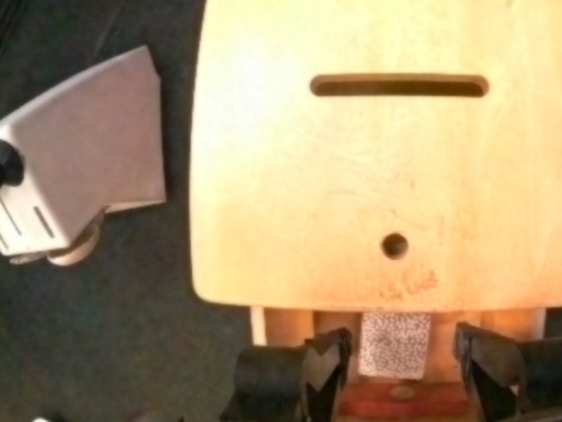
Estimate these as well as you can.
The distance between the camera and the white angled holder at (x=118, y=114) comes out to 21.4 cm.
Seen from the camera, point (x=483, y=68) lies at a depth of 10.5 cm.
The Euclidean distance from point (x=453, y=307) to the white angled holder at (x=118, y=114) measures 20.6 cm.
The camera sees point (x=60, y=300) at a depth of 31.1 cm.
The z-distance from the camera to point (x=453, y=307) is 11.2 cm.
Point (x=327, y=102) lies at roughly 12.1 cm from the camera.
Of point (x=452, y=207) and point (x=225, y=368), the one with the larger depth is point (x=225, y=368).
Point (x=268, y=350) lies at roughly 10.4 cm from the camera.
